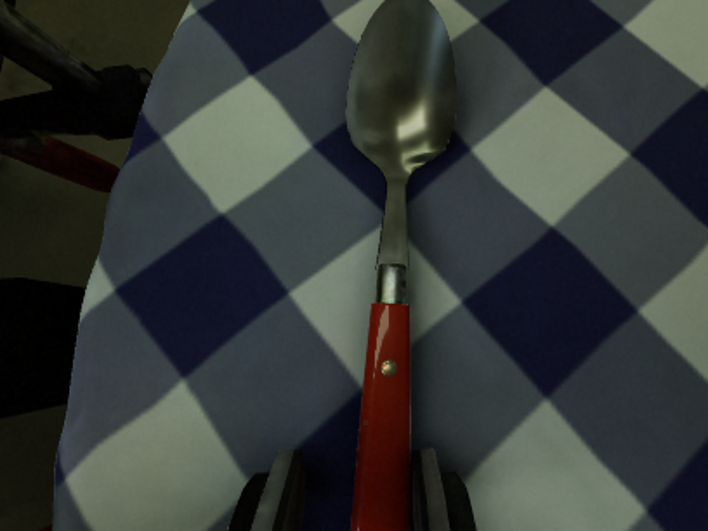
1. tcp to pixel x=606, y=158 along the approach axis, how far
(a) 53 millimetres
(b) 27 millimetres
(c) 14 millimetres
a
2. find the forward offset of the spoon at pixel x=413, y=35 from the fingertips along the approach axis
(a) 56 millimetres
(b) 93 millimetres
(c) 155 millimetres
a
3. What's the sideways correction so the jaws line up with the spoon (mm)?
19 millimetres to the right.
4. Camera view: pixel x=606, y=158 left or right of the gripper?
(a) right
(b) left
a
